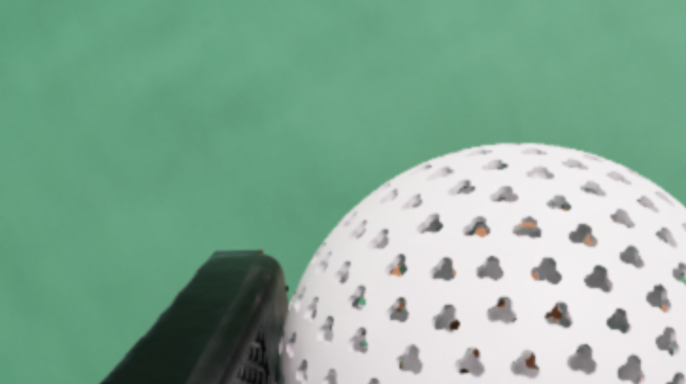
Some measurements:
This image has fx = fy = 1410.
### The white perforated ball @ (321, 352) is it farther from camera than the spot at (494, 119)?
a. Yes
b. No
b

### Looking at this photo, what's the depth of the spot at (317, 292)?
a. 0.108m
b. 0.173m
a

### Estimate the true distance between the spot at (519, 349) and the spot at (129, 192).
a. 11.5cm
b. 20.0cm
a

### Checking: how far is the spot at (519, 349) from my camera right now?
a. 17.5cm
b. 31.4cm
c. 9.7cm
c

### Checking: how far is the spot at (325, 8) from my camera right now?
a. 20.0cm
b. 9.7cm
a

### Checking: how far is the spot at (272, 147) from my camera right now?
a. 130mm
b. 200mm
b

